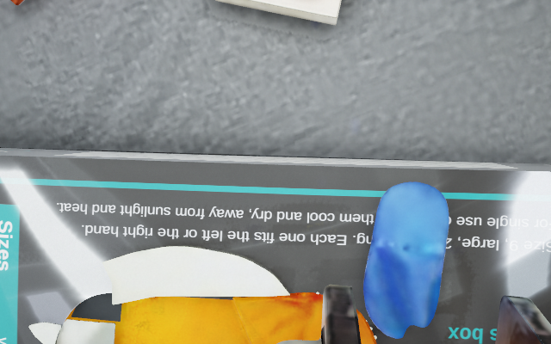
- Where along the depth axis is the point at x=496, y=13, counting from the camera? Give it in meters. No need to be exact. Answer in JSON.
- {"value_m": 0.26}
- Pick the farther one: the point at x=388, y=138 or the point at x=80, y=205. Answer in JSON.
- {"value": "point at x=388, y=138"}
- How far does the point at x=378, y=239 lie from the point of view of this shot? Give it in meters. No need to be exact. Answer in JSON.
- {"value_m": 0.20}
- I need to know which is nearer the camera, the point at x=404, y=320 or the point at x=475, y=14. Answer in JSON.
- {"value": "point at x=404, y=320"}
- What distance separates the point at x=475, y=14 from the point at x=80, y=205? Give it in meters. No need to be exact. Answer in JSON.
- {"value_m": 0.17}
